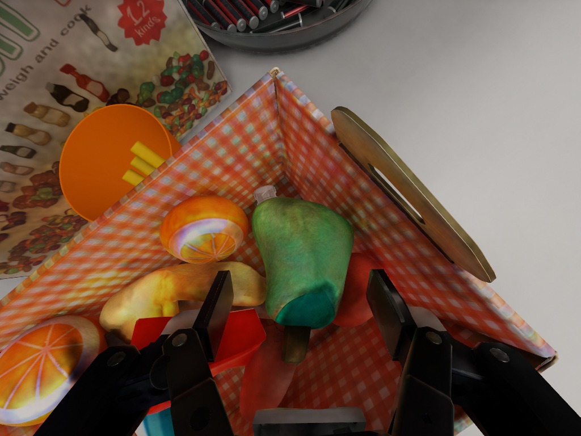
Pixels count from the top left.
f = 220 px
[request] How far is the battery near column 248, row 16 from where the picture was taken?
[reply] 21.2 centimetres
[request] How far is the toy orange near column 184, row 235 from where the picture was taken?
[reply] 12.7 centimetres
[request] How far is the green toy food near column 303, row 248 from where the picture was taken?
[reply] 11.7 centimetres
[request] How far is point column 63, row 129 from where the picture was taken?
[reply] 14.5 centimetres
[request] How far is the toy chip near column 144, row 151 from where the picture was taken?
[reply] 17.6 centimetres
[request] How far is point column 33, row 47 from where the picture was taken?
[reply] 10.9 centimetres
